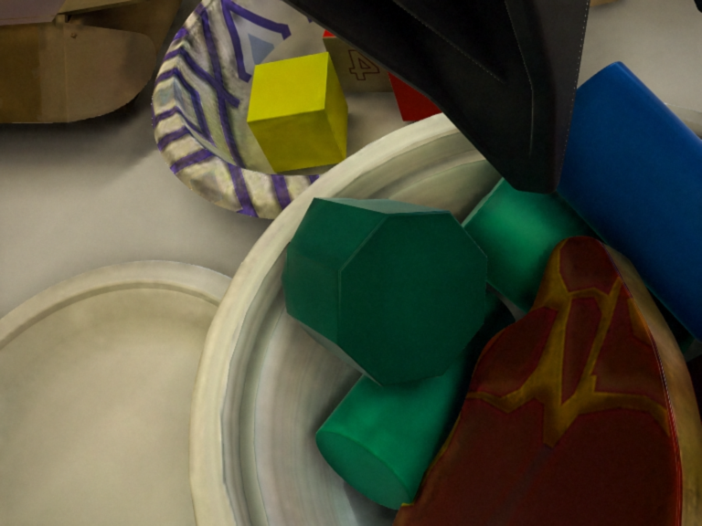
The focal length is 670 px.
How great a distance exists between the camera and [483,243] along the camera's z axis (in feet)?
0.531

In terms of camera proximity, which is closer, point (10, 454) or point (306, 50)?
point (10, 454)

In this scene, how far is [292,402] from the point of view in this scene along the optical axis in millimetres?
174

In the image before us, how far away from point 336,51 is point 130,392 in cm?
14.5

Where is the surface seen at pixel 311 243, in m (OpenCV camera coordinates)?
(-0.009, -0.005, 0.155)

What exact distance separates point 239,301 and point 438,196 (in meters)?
0.063

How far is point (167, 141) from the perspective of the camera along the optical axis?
233mm

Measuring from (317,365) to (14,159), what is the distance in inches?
8.23

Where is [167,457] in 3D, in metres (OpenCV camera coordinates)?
(-0.058, 0.061, 0.210)

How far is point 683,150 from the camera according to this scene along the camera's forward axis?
0.449 feet

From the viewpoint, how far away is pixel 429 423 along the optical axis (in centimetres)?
16.2

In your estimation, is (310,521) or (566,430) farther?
(310,521)

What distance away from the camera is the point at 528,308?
167 millimetres

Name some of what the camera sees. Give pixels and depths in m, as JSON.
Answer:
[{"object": "eight-sided green block", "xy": [422, 271], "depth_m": 0.147}, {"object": "yellow cube", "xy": [304, 103], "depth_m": 0.232}]

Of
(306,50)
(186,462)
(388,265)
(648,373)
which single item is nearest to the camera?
(648,373)

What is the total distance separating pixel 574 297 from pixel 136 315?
0.156 metres

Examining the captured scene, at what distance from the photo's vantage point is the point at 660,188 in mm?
136

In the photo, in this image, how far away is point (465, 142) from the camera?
0.178 metres
